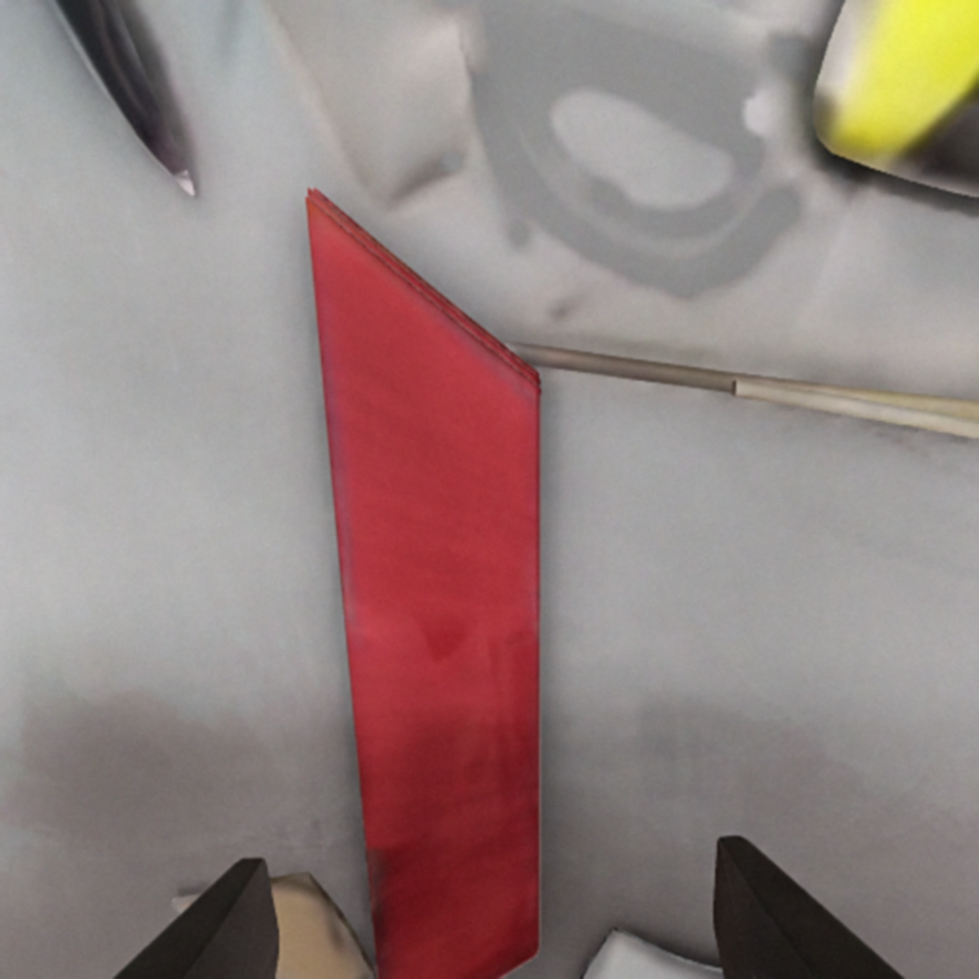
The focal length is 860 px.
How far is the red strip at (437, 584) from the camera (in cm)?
14.2
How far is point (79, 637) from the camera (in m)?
0.160
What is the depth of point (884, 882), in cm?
18.1
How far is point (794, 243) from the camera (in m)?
0.135
